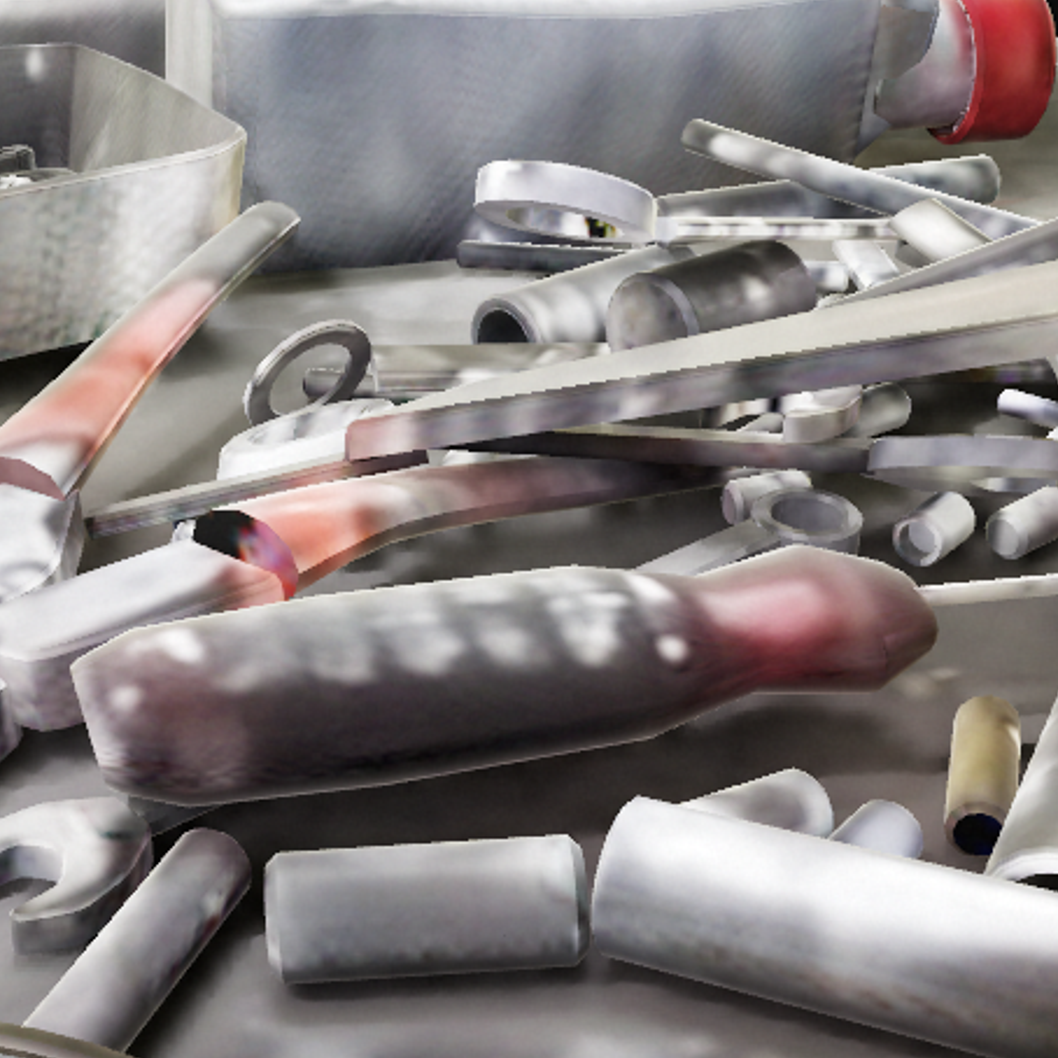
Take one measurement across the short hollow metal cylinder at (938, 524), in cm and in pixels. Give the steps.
Real span ≈ 1.5 cm
Edge pixels: (899, 554), (967, 503)
Span in the image = √((967 - 899)² + (554 - 503)²) = 85 px
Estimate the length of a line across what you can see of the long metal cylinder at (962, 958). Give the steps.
Real span ≈ 1.9 cm
Edge pixels: (940, 1043), (984, 876)
Span in the image = √((984 - 940)² + (1043 - 876)²) = 173 px
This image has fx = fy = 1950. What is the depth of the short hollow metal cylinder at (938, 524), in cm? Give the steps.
Depth = focal length · real span / span in the image = 1950 · 1.5 / 85 = 34.4 cm
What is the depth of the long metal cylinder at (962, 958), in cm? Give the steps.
Depth = focal length · real span / span in the image = 1950 · 1.9 / 173 = 21.4 cm
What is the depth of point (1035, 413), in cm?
38.9
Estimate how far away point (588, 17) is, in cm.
47.2
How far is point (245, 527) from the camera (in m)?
0.30
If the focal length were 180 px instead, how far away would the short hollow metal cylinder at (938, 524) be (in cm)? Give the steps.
Depth = focal length · real span / span in the image = 180 · 1.5 / 85 = 3.2 cm
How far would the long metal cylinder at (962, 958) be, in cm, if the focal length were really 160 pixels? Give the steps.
Depth = focal length · real span / span in the image = 160 · 1.9 / 173 = 1.8 cm
